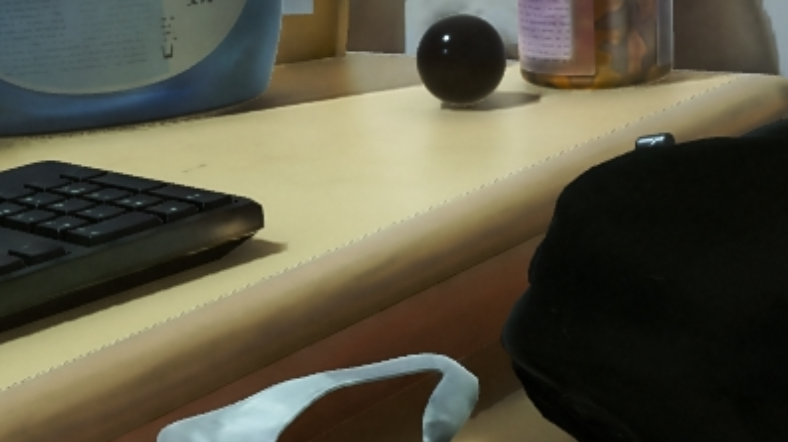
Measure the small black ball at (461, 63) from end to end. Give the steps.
True size ≈ 4.7 cm
Edge pixels: (461, 14), (461, 105)
Apparent size = 105 − 14 = 91 px
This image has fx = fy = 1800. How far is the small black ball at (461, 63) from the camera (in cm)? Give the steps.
Distance from the camera = focal length × true size ÷ apparent size = 1800 × 4.7 ÷ 91 = 93.0 cm
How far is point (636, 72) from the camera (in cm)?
98.7
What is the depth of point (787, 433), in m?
0.463
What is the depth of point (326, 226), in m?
0.754
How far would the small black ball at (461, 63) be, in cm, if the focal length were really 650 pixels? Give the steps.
Distance from the camera = focal length × true size ÷ apparent size = 650 × 4.7 ÷ 91 = 33.6 cm
